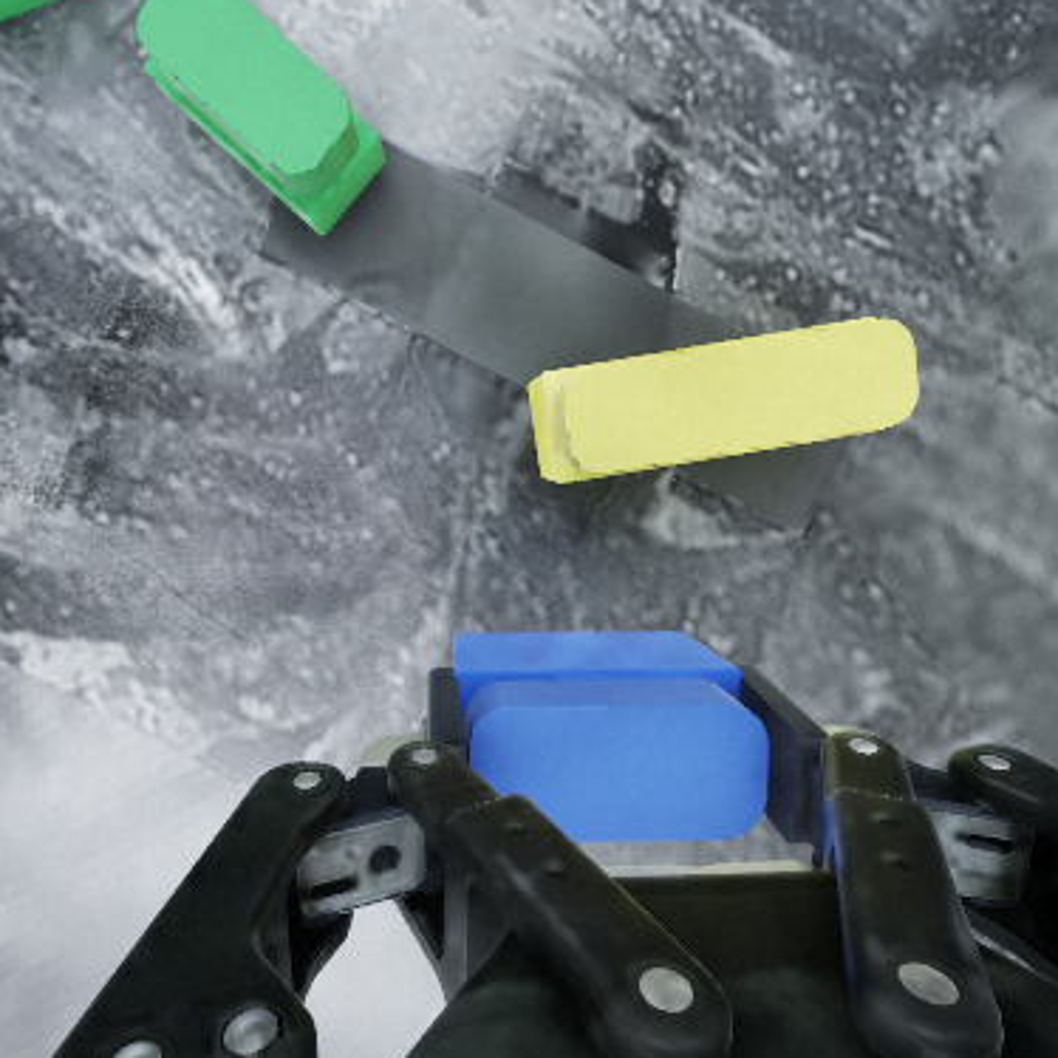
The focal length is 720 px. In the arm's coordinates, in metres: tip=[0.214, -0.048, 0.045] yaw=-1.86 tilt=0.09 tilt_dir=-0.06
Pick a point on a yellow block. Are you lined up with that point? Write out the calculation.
Yellow block: pixel (592, 420)
Spot straight below the gripper: (546, 617)
Gap right in the picture ≈ 0.004 m
Gap up in the picture ≈ 0.066 m
Picture right, in the arm's axes = (cos(yaw), sin(yaw)) = (cos(-1.86), sin(-1.86)) = (-0.285, -0.958)
Picture up, in the arm's axes = (-sin(yaw), cos(yaw)) = (0.958, -0.285)
Move = gap right × picture right + gap up × picture up = 0.004 × (-0.285, -0.958) + 0.066 × (0.958, -0.285) = (0.062, -0.023) m
New position = tip + move = (0.214, -0.048) + (0.062, -0.023) = (0.276, -0.071) m
Distance to move = √(0.062² + (-0.023)²) = 0.066 m
Lined up (within 0.02 m)? 0.066 ≥ 0.02, so no
